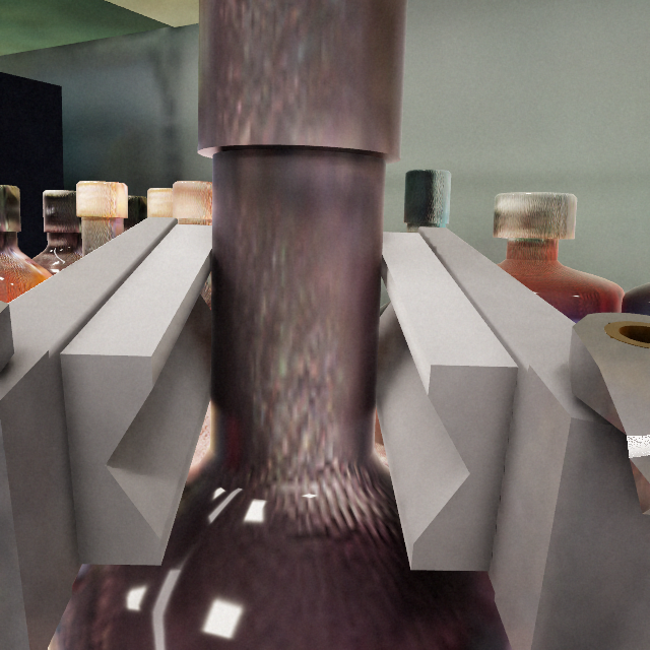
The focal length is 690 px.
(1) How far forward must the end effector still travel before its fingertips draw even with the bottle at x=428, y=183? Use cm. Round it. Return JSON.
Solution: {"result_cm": 31}
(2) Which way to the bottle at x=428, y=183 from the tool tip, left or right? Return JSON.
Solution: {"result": "right"}
